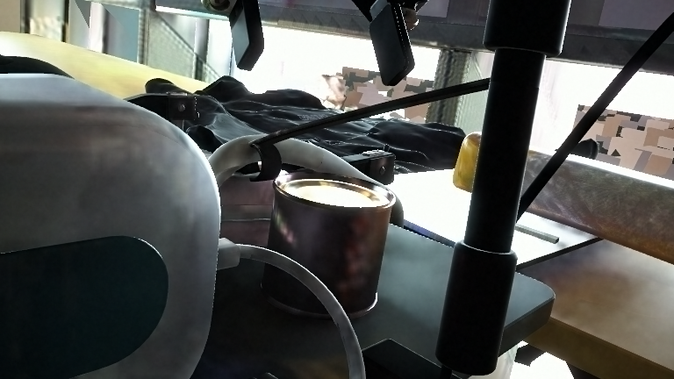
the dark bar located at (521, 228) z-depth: 49.0 centimetres
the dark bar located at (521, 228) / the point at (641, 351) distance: 15.2 centimetres
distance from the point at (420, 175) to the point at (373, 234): 38.2 centimetres
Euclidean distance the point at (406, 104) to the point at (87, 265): 15.3 centimetres
